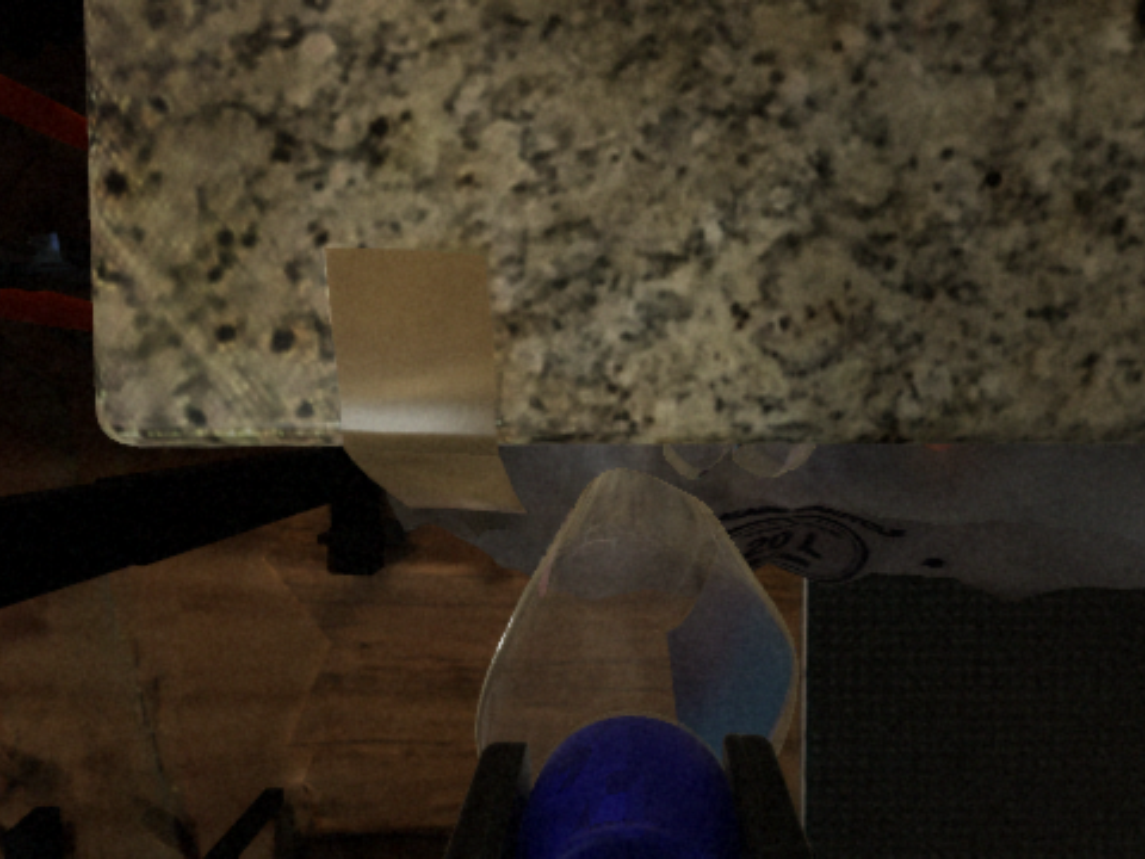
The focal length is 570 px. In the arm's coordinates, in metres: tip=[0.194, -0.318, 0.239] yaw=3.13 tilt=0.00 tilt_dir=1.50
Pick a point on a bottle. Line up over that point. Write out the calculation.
Bottle: at (678, 600)
Spot straight below the gripper: (626, 551)
Error right in the picture ≈ 0.010 m
Error up in the picture ≈ 0.025 m (as if seen from straight overhead; perspective puts the point's pixel below the landing spot)
Picture right, in the arm's axes = (cos(yaw), sin(yaw)) = (cos(3.13), sin(3.13)) = (-1.000, 0.012)
Picture up, in the arm's axes = (-sin(yaw), cos(yaw)) = (-0.012, -1.000)
Move = error right × picture right + error up × picture up = 0.010 × (-1.000, 0.012) + 0.025 × (-0.012, -1.000) = (-0.010, -0.025) m
Goal = tip + move = (0.194, -0.318) + (-0.010, -0.025) = (0.184, -0.343) m
Length of the move = √((-0.010)² + (-0.025)²) = 0.027 m
Lined up before moving (within 0.02 m)? 0.027 ≥ 0.02, so no
